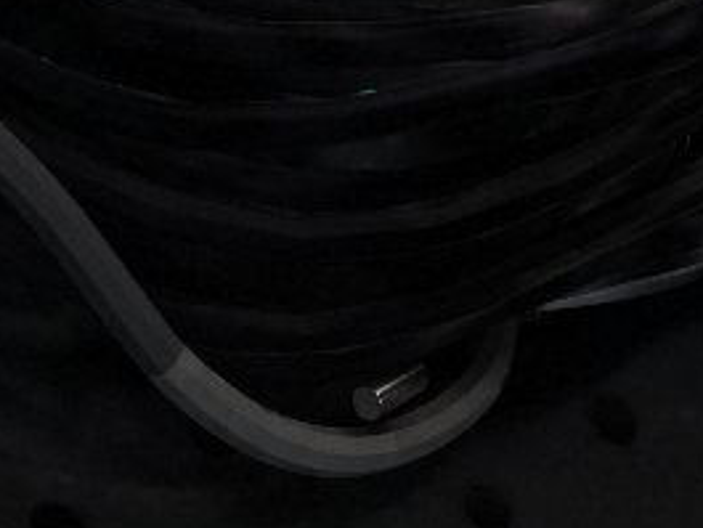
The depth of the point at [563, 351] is 0.400 meters.
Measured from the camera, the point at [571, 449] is 0.392 meters away.
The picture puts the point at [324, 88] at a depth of 0.365 meters.
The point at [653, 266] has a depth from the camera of 0.392 meters.
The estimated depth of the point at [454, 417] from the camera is 0.372 meters.
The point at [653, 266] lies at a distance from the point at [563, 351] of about 0.017 meters.
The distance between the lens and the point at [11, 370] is 0.360 meters.
